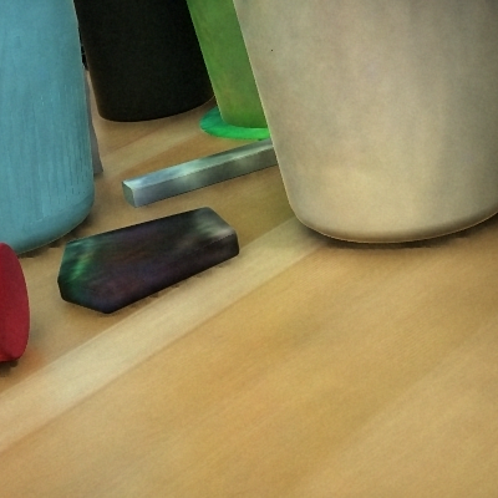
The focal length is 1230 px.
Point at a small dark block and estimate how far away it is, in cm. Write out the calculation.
Pixel: (156, 267)
Edge pixels: (58, 285), (237, 239)
Apparent size = sqrt((237 - 58)^2 + (285 - 239)^2) = 185 px
Real size ≈ 6.1 cm
Distance from the camera = focal length * real size / apparent size = 1230 * 6.1 / 185 = 40.6 cm
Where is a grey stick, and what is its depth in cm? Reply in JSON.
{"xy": [159, 187], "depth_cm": 47.5}
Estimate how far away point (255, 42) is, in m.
0.386
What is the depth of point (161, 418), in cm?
32.0
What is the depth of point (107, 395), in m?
0.337
